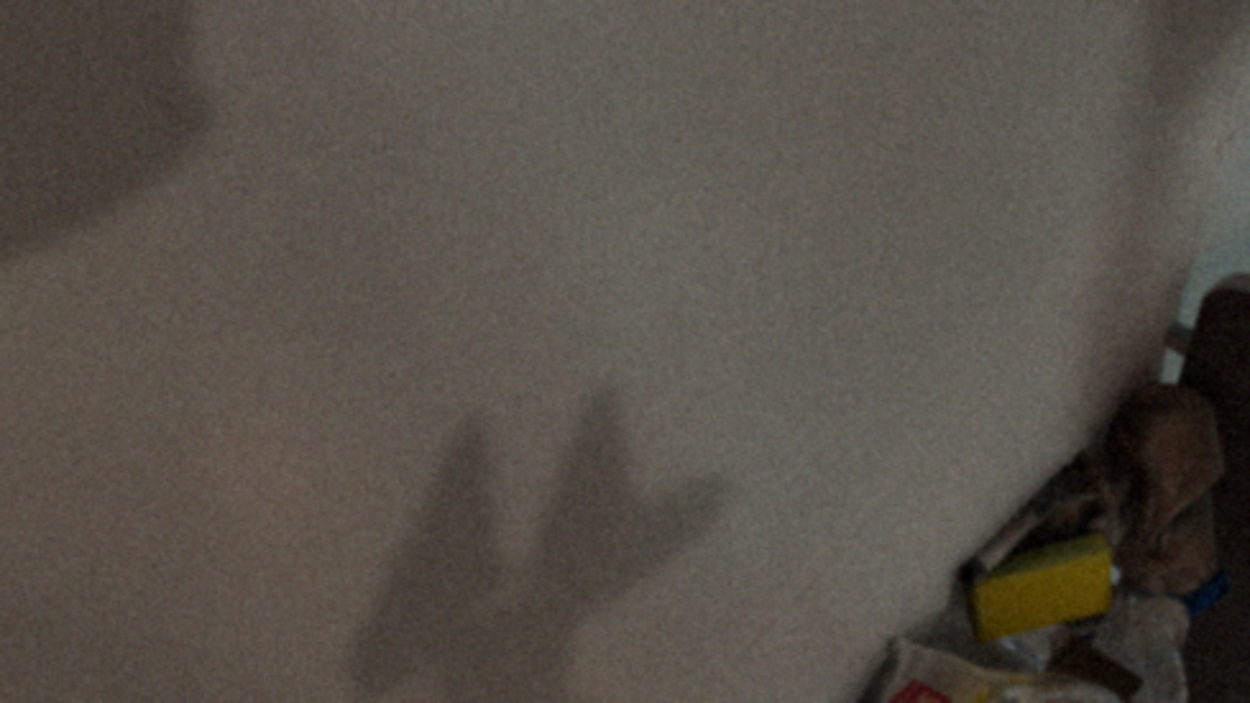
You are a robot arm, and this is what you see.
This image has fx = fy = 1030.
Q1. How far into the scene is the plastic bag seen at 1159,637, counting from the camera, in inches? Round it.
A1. 32 inches.

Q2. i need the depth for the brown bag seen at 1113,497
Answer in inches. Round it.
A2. 32 inches.

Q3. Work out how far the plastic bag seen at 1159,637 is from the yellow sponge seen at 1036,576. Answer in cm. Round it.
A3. 13 centimetres.

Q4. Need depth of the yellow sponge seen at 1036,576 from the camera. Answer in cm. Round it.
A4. 79 centimetres.

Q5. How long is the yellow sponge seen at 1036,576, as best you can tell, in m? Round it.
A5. 0.11 metres.

